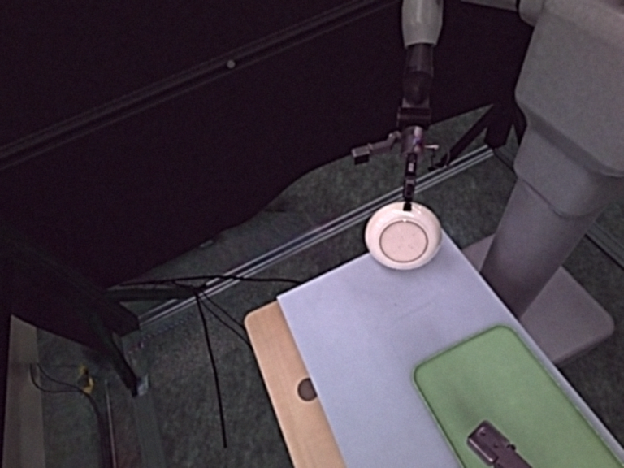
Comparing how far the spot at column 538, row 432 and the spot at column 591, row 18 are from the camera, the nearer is the spot at column 591, row 18.
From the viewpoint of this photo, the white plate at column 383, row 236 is 89.9 centimetres away.
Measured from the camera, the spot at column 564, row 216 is 75.4 centimetres away.
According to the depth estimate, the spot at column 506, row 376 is 81.5 centimetres from the camera.
